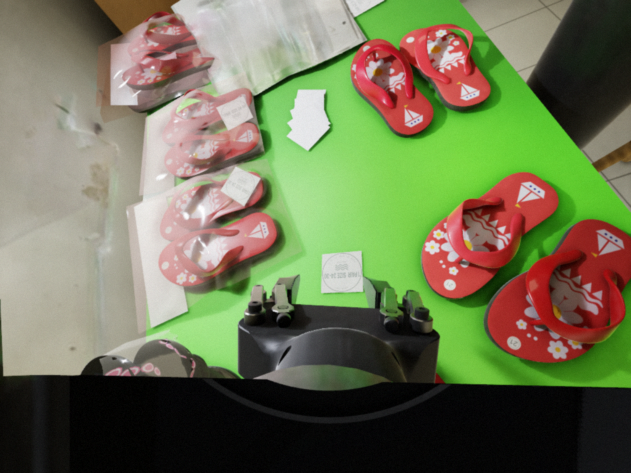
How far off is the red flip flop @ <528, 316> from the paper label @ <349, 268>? 17.5 centimetres
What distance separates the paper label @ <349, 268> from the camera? 32.1 centimetres
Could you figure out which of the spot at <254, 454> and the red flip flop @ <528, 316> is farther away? the red flip flop @ <528, 316>
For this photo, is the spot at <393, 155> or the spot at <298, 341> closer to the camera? the spot at <298, 341>
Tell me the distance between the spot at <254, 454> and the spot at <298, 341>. 8.6 centimetres
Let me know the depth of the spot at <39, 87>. 78.7 centimetres
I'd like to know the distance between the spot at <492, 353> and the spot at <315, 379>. 28.8 centimetres
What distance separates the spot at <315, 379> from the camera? 4.9 centimetres
